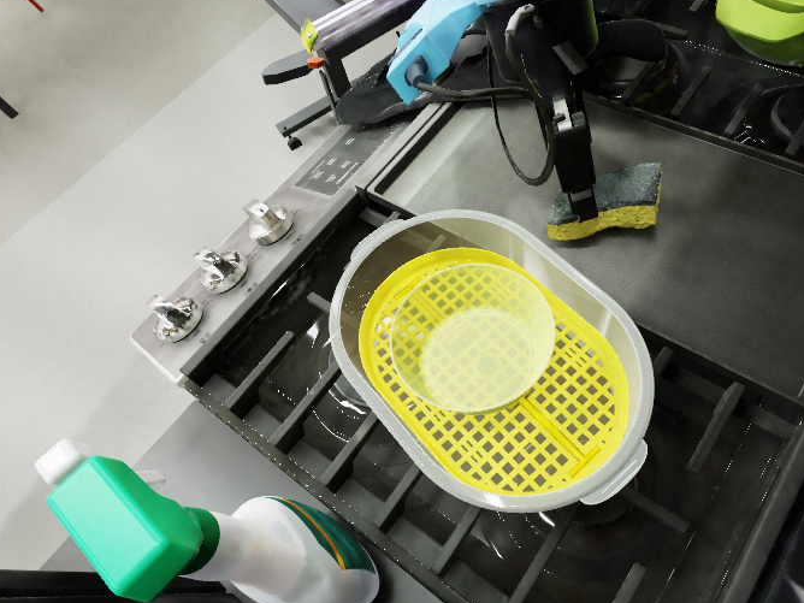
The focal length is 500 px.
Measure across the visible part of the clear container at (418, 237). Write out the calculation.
Real size ~ 26.4 cm
Opposite edges: (352, 251), (631, 478)
Apparent size = sqrt((631 - 352)**2 + (478 - 251)**2) = 360 px
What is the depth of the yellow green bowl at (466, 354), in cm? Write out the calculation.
Real size ~ 11.9 cm
Opposite edges: (415, 395), (529, 281)
Apparent size = sqrt((529 - 415)**2 + (395 - 281)**2) = 161 px
Distance from the camera = focal length * real size / apparent size = 500 * 11.9 / 161 = 37.0 cm
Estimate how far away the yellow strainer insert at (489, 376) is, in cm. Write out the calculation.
Real size ~ 15.7 cm
Opposite edges: (423, 442), (564, 302)
Apparent size = sqrt((564 - 423)**2 + (442 - 302)**2) = 199 px
Distance from the camera = focal length * real size / apparent size = 500 * 15.7 / 199 = 39.4 cm
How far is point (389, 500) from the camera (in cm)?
38.2
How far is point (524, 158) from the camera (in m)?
0.518
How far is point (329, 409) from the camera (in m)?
0.487
